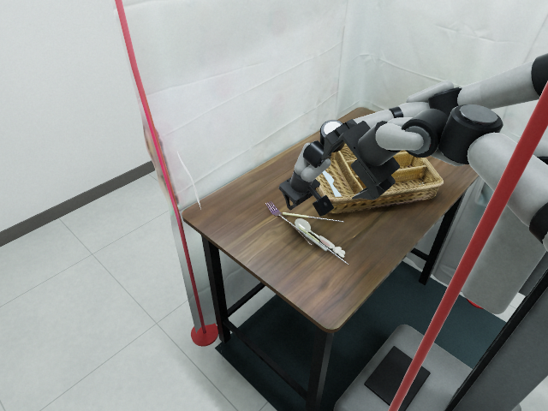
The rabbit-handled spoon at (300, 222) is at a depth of 1.14m.
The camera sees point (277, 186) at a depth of 1.29m.
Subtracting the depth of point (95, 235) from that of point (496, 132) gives -1.68m.
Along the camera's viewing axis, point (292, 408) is 1.46m out.
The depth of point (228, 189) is 1.28m.
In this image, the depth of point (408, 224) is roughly 1.15m.
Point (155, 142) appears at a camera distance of 1.03m.
